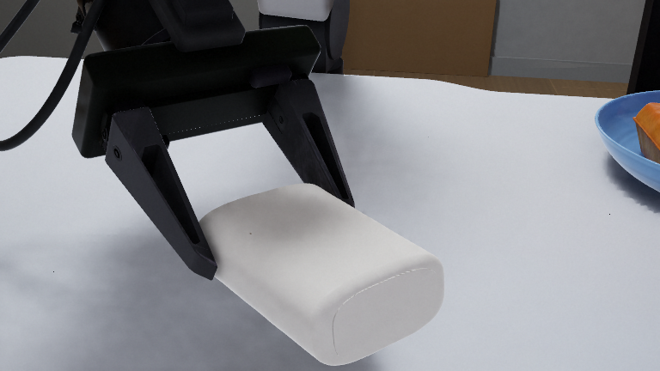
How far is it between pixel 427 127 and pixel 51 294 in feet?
1.031

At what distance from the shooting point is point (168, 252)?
406mm

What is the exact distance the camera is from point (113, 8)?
341mm

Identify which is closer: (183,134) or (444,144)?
(183,134)

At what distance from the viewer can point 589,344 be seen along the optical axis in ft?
1.131

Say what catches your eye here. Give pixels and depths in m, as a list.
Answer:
- white block (370, 305): 0.261 m

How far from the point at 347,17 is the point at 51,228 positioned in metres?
0.408

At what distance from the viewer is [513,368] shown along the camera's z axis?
0.327 meters

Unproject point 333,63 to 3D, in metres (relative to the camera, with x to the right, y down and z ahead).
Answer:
(0.004, -0.114, 0.742)

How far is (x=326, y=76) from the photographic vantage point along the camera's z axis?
0.700 m

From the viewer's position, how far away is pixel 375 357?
0.331 metres

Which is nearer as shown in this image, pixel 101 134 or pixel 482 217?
pixel 101 134

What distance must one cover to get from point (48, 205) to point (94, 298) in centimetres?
10.8

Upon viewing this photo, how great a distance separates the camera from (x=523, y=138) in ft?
1.885

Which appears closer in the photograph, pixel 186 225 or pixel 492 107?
pixel 186 225

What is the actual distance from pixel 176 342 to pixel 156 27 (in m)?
0.132

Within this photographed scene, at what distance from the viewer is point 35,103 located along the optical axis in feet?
2.001

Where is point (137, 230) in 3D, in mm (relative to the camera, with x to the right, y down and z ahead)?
(-104, 24, 427)
